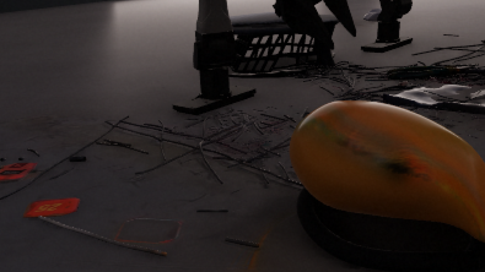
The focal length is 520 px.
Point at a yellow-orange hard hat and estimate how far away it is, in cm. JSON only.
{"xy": [364, 179], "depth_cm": 45.9}
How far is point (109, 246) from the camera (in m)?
0.585
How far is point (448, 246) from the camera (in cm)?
52.5
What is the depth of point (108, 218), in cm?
65.3
